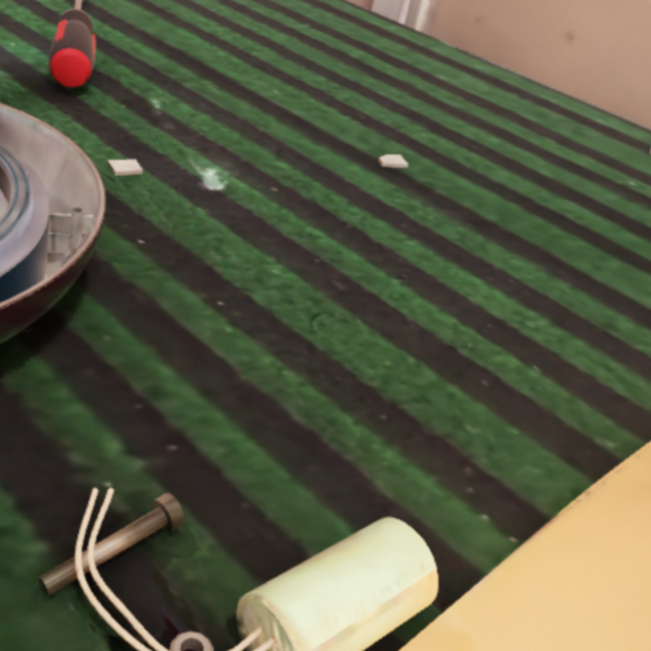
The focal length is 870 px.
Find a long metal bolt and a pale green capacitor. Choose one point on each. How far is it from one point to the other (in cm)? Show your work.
Long metal bolt: pixel (169, 507), depth ≈ 26.4 cm
Pale green capacitor: pixel (322, 610), depth ≈ 22.5 cm
Gap across the image ≈ 4.6 cm
Depth gap = 26.4 − 22.5 = 3.9 cm
Total distance = √(gap across the image² + depth gap²) = √(4.6² + 3.9²) = 6.0 cm
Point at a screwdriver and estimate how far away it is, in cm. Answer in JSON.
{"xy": [75, 57], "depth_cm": 52.3}
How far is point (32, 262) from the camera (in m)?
0.33
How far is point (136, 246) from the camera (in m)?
0.41
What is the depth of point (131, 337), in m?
0.35
